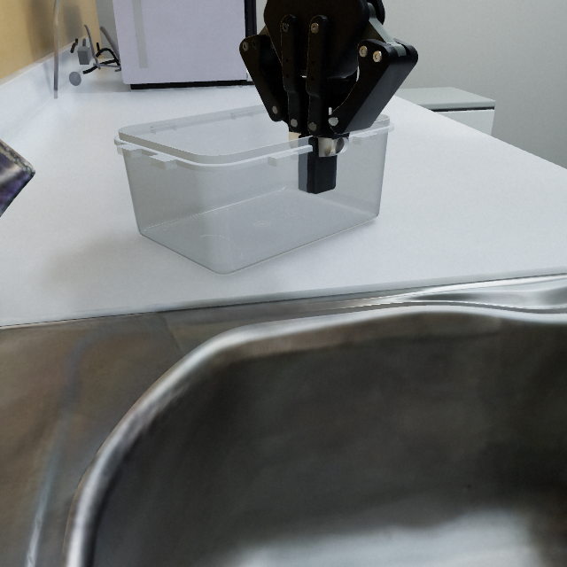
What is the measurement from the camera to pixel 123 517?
24.4 centimetres

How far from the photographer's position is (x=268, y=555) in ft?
1.25

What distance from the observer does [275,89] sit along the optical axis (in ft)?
1.25

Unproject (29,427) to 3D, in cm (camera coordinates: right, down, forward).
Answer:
(-11.0, 6.3, 24.4)

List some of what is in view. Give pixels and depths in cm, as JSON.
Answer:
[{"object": "clear container", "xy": [238, 204], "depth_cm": 34.0}]

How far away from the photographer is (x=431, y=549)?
394 mm

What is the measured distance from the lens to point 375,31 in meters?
0.31

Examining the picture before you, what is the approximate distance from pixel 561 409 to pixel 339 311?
180 millimetres

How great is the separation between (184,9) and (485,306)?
910 millimetres

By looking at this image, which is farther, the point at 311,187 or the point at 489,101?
the point at 489,101

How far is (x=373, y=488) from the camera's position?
1.251 feet

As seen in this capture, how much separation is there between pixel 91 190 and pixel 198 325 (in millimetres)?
280

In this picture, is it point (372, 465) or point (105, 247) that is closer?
point (372, 465)

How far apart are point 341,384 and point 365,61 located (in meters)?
0.19

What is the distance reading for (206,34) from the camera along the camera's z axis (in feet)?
3.47

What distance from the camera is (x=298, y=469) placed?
363mm

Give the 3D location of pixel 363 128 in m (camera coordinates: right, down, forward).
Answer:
(0.049, -0.095, 0.345)

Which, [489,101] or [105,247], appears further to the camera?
[489,101]
